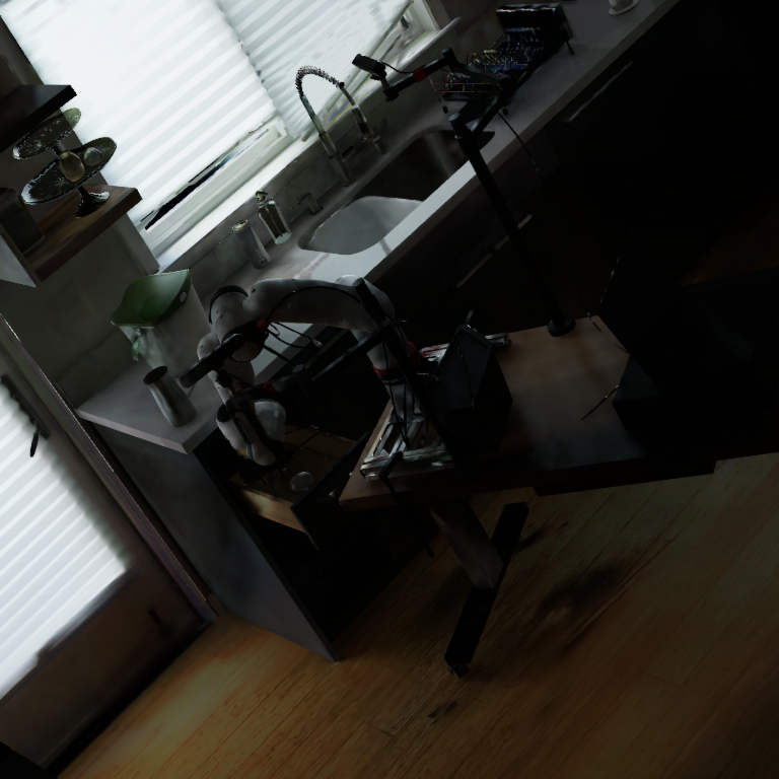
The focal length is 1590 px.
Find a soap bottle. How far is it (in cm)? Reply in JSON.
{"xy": [271, 212], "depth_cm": 501.2}
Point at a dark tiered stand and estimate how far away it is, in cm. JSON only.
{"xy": [88, 203], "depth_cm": 450.2}
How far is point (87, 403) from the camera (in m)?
4.802
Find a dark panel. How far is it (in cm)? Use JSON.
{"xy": [342, 579], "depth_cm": 475.3}
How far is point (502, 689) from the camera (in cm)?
435.5
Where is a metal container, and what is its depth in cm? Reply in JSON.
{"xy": [183, 415], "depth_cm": 437.9}
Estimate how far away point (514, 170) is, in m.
4.938
